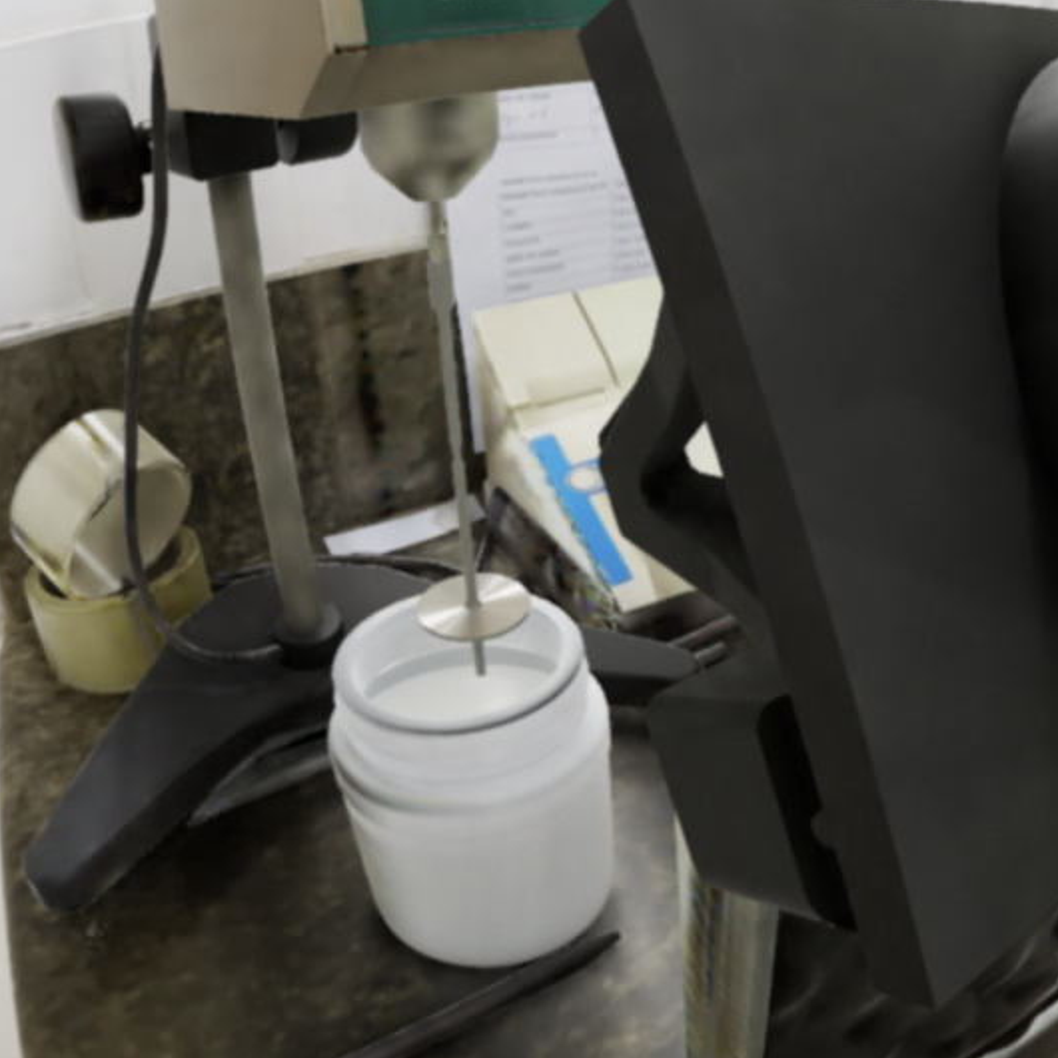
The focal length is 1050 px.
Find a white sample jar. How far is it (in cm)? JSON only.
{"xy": [434, 827], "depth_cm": 28.8}
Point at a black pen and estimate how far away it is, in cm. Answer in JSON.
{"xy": [561, 965], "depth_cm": 31.8}
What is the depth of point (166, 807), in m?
0.35
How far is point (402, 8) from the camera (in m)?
0.16
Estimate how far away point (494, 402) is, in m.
0.54
